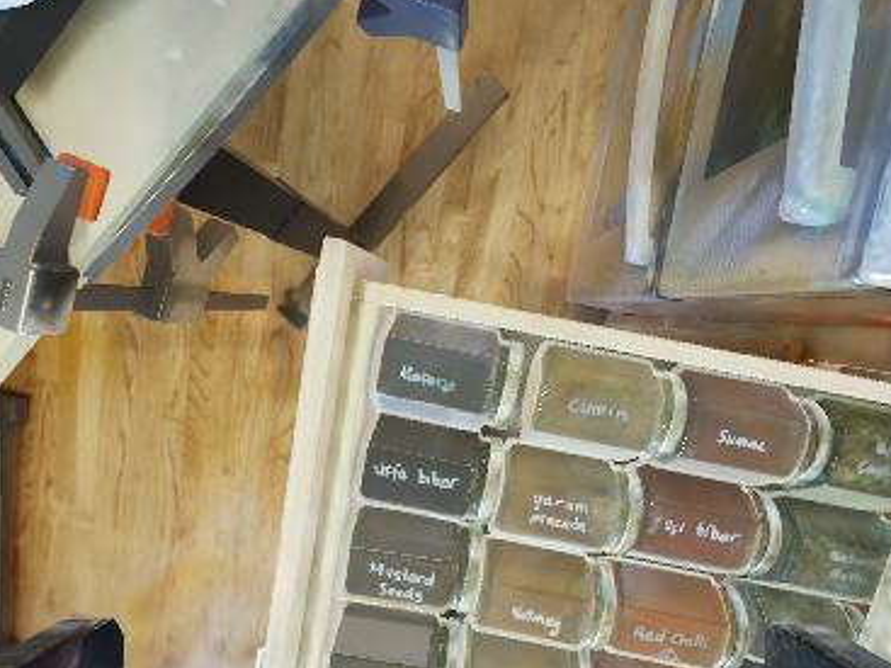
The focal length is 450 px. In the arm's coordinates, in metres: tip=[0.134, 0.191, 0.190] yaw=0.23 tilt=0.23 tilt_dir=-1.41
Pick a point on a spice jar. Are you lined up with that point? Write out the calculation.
Spice jar: pixel (375, 542)
Spot straight below the gripper: (465, 381)
Gap right in the picture ~ -0.065 m
Gap up in the picture ~ -0.119 m
Picture right, in the arm's axes = (cos(yaw), sin(yaw)) = (cos(0.23), sin(0.23)) = (0.974, 0.228)
Picture up, in the arm's axes = (-sin(yaw), cos(yaw)) = (-0.228, 0.974)
Move = gap right * picture right + gap up * picture up = -0.065 * (0.974, 0.228) + (-0.119) * (-0.228, 0.974) = (-0.036, -0.131) m
New position = tip + move = (0.134, 0.191) + (-0.036, -0.131) = (0.098, 0.060) m
Distance to move = sqrt((-0.036)**2 + (-0.131)**2) = 0.136 m
Lined up (within 0.02 m)? 0.136 >= 0.02, so no
